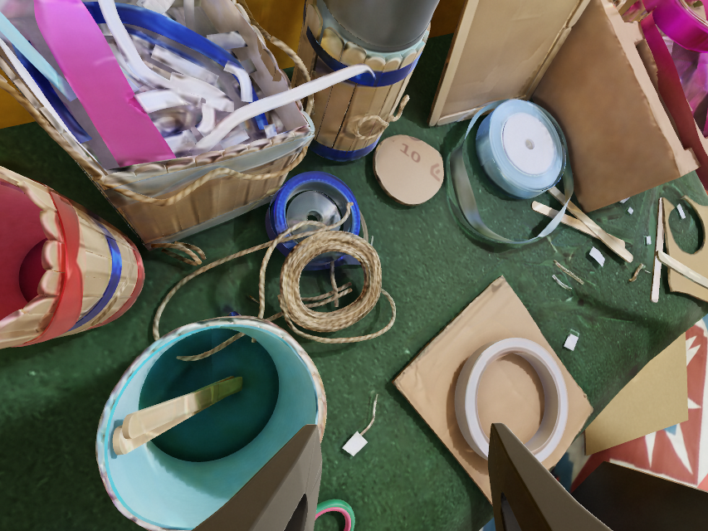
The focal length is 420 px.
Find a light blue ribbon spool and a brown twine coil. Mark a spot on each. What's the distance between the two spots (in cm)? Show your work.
Light blue ribbon spool: at (529, 148), depth ≈ 38.9 cm
Brown twine coil: at (368, 255), depth ≈ 28.5 cm
Gap across the image ≈ 17.0 cm
Depth gap = 38.9 - 28.5 = 10.4 cm
Distance = sqrt(gap across the image^2 + depth gap^2) = sqrt(17.0^2 + 10.4^2) = 19.9 cm
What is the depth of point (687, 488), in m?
0.557
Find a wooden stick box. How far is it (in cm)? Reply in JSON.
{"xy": [160, 178], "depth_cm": 17.3}
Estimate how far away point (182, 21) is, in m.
0.203
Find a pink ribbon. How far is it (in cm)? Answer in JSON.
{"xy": [651, 34], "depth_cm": 34.5}
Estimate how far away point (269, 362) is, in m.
0.273
